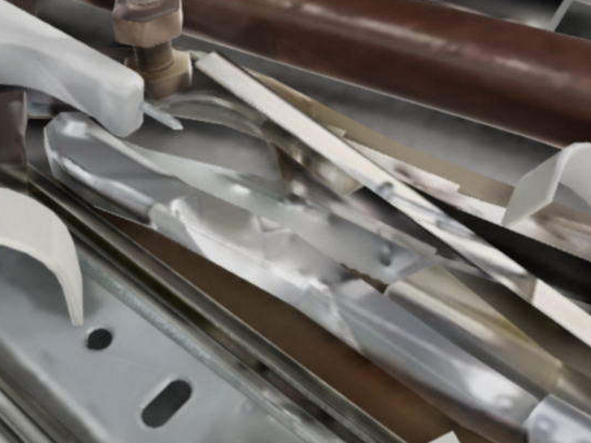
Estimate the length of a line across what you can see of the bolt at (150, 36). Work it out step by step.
True span ≈ 1.4 cm
Endpoints: (118, 42), (181, 32)
Span in pixels = √((181 - 118)² + (42 - 32)²) = 64 px
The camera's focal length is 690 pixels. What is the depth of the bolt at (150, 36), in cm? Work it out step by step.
Distance from the camera = focal length · true span / span in pixels = 690 · 1.4 / 64 = 15.1 cm
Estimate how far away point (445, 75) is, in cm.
14.9
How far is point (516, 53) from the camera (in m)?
0.144
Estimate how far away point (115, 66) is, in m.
0.146
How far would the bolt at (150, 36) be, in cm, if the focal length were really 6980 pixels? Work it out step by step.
Distance from the camera = focal length · true span / span in pixels = 6980 · 1.4 / 64 = 152.7 cm
